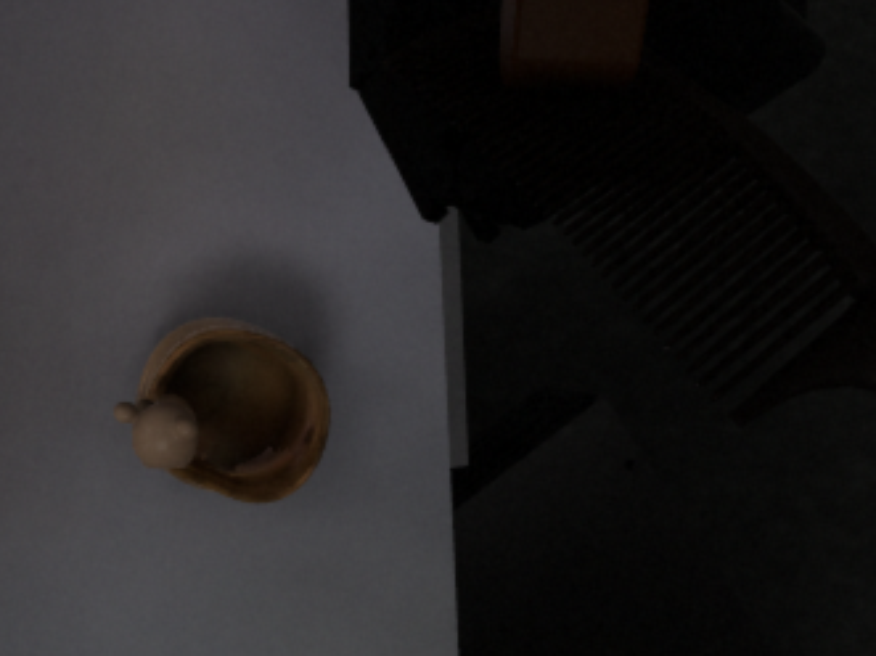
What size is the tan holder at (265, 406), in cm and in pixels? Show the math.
True size: about 7.0 cm
Opposite edges: (195, 486), (263, 328)
Apparent size = sqrt((263 - 195)^2 + (486 - 328)^2) = 172 px
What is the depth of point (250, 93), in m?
0.415
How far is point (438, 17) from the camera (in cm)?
22.7
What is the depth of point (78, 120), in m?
0.399
